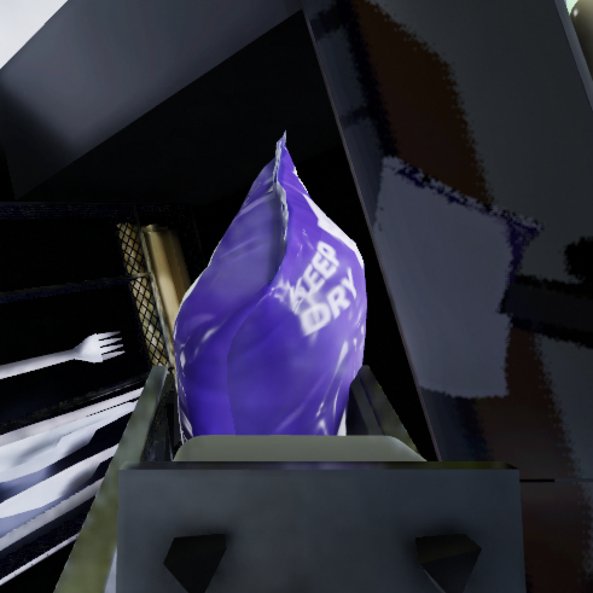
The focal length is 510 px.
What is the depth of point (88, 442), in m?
0.431
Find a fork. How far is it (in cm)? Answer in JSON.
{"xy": [88, 352], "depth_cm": 45.4}
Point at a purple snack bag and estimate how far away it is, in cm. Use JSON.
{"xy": [289, 309], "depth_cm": 10.0}
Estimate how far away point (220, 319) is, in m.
0.097
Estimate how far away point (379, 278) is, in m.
0.519
